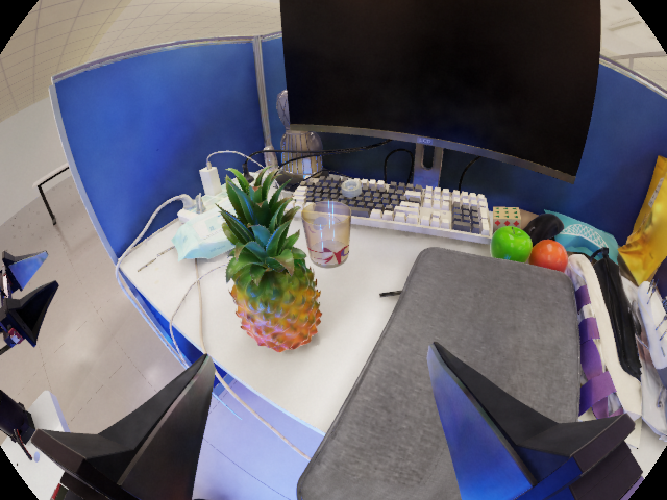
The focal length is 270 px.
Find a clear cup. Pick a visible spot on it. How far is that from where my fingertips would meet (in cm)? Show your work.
Where the fingertips would meet: at (313, 364), depth: about 10.0 cm
Clear cup: at (328, 242), depth: about 40.7 cm
Forward = object depth - fingertip depth = 40.7 - 10.0 = 30.7 cm
Right of the fingertips: about 0.1 cm
Down from the fingertips: about -5.8 cm
Straight-line distance = sqrt(forward^2 + right^2 + down^2) = sqrt(30.7^2 + 0.1^2 + (-5.8)^2) = 31.2 cm
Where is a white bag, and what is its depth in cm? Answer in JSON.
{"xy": [595, 365], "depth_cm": 20.3}
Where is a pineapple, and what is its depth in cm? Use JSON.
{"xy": [271, 275], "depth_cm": 26.7}
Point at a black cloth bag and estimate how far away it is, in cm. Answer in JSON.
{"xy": [622, 303], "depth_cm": 24.4}
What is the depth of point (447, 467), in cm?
18.0
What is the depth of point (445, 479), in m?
0.17
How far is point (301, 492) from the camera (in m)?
0.17
